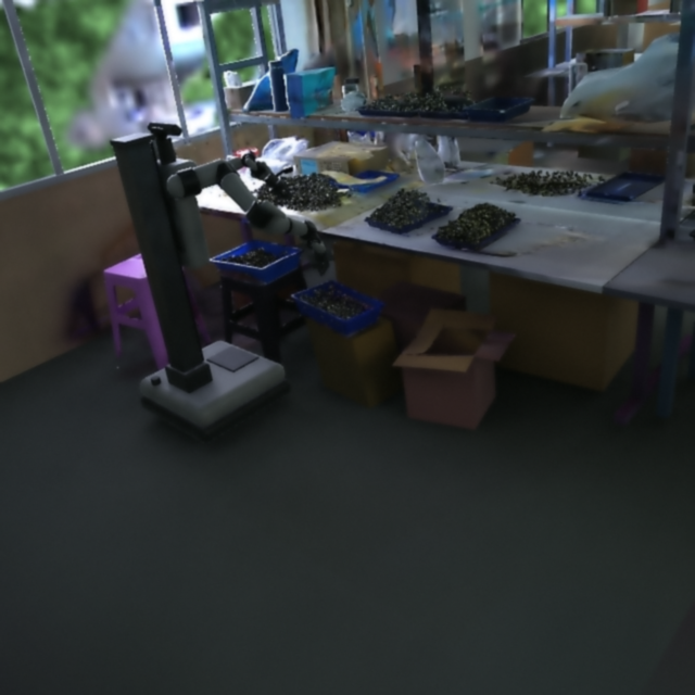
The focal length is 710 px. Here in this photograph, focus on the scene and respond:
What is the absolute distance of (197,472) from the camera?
2821 millimetres

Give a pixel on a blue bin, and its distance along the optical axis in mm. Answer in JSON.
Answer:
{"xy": [353, 324], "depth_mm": 2890}

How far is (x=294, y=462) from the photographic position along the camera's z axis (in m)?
2.812

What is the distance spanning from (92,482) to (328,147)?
83.97 inches

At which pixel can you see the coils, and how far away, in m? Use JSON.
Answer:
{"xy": [469, 228], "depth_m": 2.697}

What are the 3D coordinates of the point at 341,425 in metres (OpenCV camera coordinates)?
(-0.025, 0.326, 3.002)

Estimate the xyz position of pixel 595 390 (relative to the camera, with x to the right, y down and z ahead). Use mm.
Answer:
(1048, 181, 3017)

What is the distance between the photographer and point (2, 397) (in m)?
3.545

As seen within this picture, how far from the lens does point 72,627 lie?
2199 mm

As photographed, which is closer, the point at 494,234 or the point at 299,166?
the point at 494,234

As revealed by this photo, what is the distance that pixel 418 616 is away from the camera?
2088mm

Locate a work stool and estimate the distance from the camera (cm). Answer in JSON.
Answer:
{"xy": [269, 303], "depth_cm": 322.8}

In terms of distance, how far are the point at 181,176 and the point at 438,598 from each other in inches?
66.17

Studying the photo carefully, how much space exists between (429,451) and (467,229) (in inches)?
33.89

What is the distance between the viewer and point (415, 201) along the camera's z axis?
9.835ft

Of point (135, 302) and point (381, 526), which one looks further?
point (135, 302)

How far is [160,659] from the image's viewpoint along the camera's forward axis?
6.744 ft

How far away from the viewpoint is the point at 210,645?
2080 millimetres

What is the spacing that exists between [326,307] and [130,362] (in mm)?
1291
